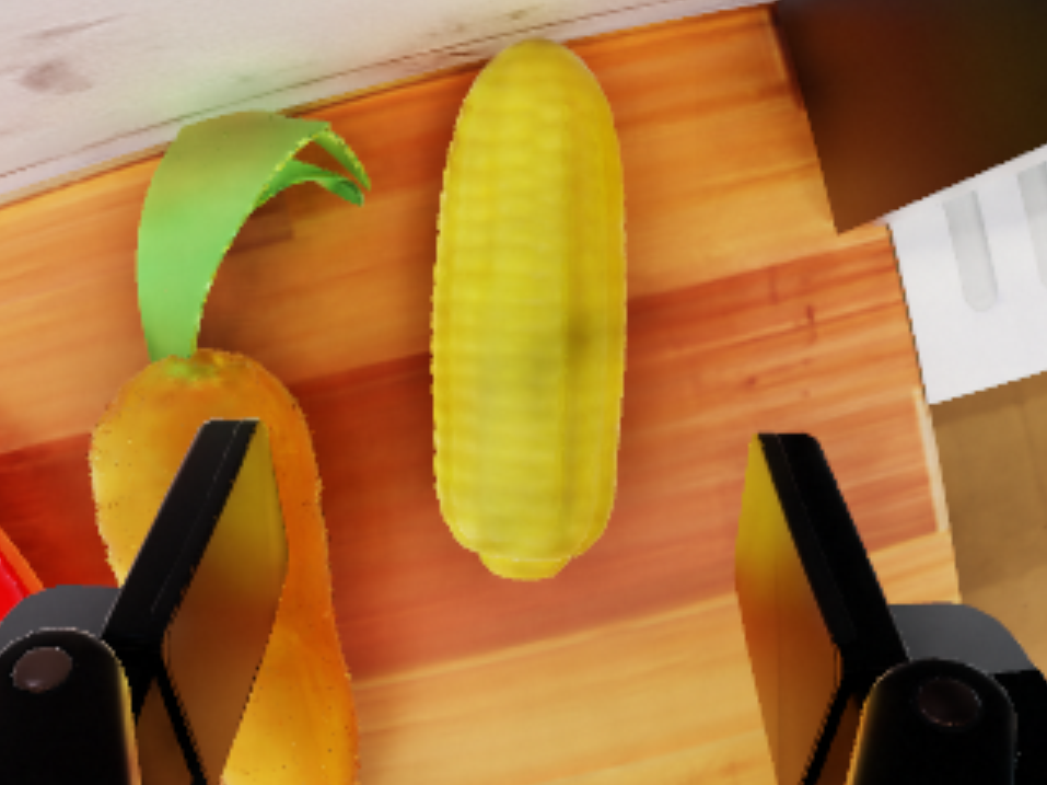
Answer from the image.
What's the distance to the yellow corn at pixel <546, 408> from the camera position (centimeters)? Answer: 15.0
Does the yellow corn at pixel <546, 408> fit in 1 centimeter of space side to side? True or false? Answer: False.
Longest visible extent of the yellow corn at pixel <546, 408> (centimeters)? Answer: 8.9
